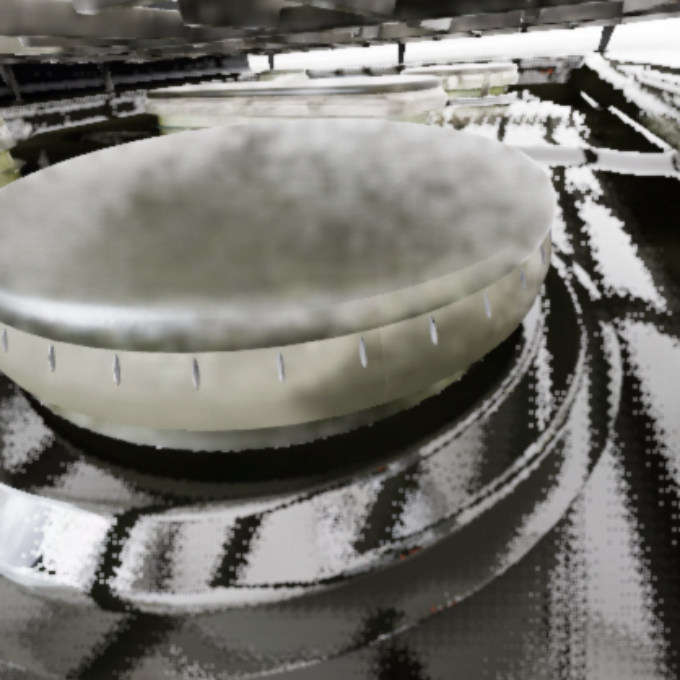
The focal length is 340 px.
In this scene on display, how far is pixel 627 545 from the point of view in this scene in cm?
4.4

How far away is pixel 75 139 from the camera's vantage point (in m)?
0.224

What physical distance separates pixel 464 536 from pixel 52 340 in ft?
0.159

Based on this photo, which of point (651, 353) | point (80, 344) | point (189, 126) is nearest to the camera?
point (80, 344)

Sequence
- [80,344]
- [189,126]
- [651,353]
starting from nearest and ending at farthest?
[80,344] < [651,353] < [189,126]

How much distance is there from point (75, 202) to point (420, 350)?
5.9cm

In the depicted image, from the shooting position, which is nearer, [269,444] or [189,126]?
[269,444]

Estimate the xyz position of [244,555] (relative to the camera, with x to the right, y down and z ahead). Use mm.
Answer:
(-10, 20, 39)

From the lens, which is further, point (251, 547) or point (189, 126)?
point (189, 126)

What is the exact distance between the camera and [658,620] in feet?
0.131

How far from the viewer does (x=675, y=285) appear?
0.257 ft

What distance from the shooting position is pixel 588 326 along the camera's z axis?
0.068 meters

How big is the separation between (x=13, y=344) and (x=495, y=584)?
0.186ft

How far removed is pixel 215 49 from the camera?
0.252 metres

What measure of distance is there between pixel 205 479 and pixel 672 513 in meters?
0.050

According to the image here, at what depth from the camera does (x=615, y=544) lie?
0.044 metres

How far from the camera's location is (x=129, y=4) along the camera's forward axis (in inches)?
2.06

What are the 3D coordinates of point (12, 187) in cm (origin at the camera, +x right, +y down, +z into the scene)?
(-6.8, -3.2, 5.6)

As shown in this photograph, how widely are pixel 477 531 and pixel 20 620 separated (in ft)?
0.150

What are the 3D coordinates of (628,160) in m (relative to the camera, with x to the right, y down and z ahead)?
(0.110, -0.074, 0.137)

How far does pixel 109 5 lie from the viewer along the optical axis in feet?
0.174

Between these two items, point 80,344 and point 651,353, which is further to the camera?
point 651,353

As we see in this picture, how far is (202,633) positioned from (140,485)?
0.048 ft
